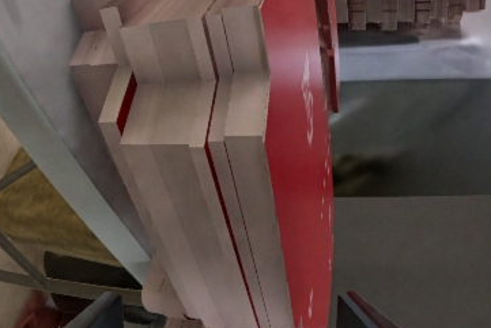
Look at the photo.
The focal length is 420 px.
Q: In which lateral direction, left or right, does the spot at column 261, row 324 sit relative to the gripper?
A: right
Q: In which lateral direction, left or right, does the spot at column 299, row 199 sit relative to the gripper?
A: right
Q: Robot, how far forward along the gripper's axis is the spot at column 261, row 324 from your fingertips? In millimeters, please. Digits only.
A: 15
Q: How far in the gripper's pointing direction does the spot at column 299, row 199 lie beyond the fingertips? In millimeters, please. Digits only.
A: 12
